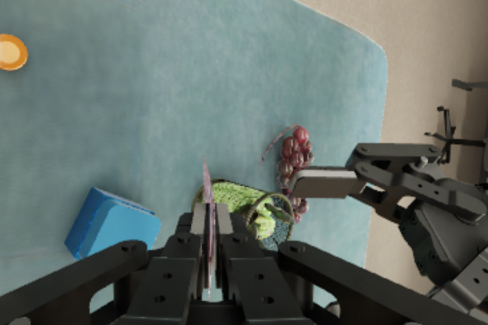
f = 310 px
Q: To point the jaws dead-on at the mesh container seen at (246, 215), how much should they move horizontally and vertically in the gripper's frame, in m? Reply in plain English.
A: Go 0.039 metres right and 0.067 metres down.
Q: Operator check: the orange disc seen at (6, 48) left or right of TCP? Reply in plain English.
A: Left.
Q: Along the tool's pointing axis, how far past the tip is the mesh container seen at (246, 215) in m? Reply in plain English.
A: 0.183 metres ahead.
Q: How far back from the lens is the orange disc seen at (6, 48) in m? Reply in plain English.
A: Roughly 0.265 metres.
